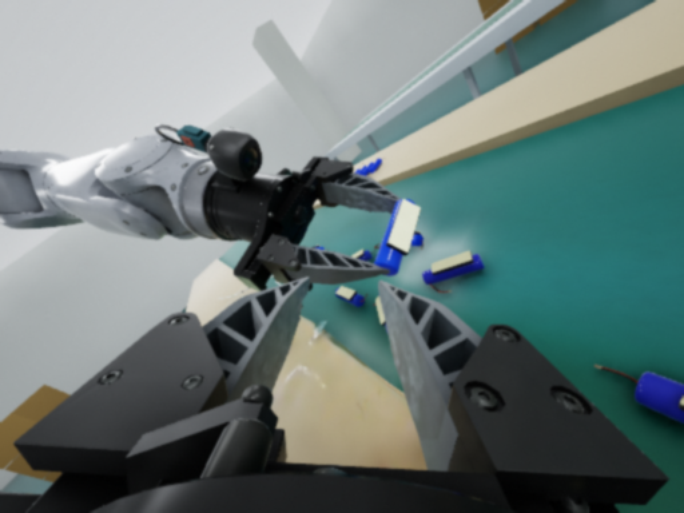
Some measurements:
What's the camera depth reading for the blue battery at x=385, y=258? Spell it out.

One hundred fifty-six millimetres

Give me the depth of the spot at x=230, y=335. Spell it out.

Sixty-four millimetres

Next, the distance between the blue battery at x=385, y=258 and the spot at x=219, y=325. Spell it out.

One hundred eleven millimetres

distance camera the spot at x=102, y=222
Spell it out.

Two hundred sixty-two millimetres

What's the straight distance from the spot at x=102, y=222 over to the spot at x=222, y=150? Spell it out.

Two hundred twenty-five millimetres

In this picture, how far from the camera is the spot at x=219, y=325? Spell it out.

Sixty-eight millimetres

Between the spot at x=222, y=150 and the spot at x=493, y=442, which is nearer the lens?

The spot at x=493, y=442

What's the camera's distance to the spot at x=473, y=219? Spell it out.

Three hundred eighteen millimetres

